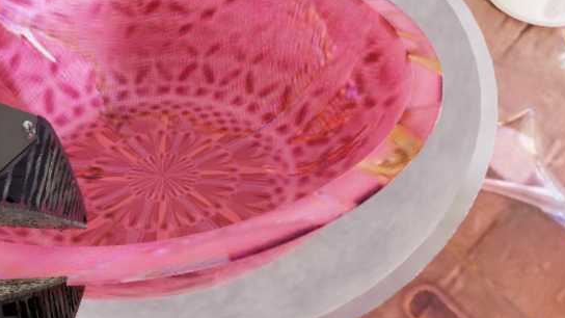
Find the distance between the point at (384, 264) and the camera. Measure in meters. Just the number.
0.332
how far is the point at (246, 100) from the point at (212, 176) in real life
Measure in meters. Just the number.
0.068
What is the distance between the camera and the point at (367, 96), in meters? Just the number.
0.307
